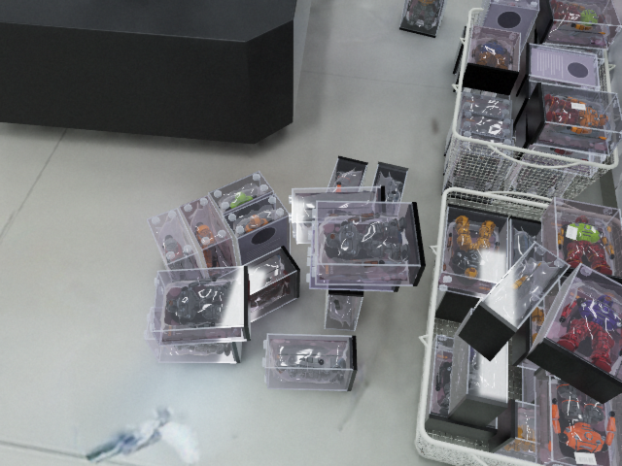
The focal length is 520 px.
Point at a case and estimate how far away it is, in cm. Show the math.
Position in the image: (387, 246)
Endpoints: (314, 243), (422, 243)
Size in the image = 422 − 314 = 108 px
Physical size ≈ 11.7 cm
Distance = focal length × physical size / size in the image = 520 × 11.7 / 108 = 56.3 cm
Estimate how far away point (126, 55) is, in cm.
78.6
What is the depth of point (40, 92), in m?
0.864
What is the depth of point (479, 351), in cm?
61.5
